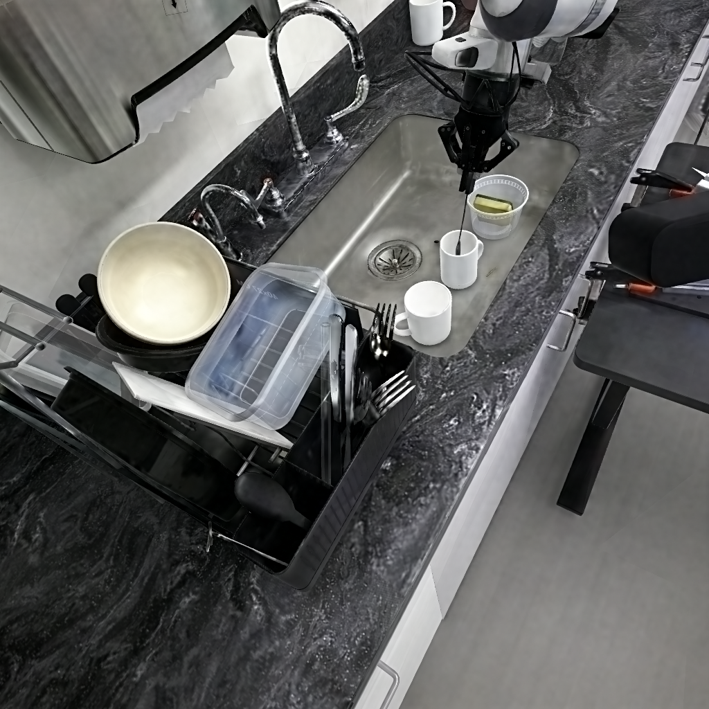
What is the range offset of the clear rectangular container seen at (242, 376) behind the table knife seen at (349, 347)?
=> 16.1 cm
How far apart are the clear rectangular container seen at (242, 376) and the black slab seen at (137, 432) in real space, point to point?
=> 18.8 cm
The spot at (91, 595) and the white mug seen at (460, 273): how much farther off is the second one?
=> 30.7 cm
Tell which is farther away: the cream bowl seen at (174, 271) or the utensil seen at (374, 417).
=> The cream bowl
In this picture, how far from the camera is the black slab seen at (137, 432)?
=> 41.9 cm
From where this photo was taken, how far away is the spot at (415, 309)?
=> 88.1 cm
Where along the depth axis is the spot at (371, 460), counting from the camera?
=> 51.6 cm
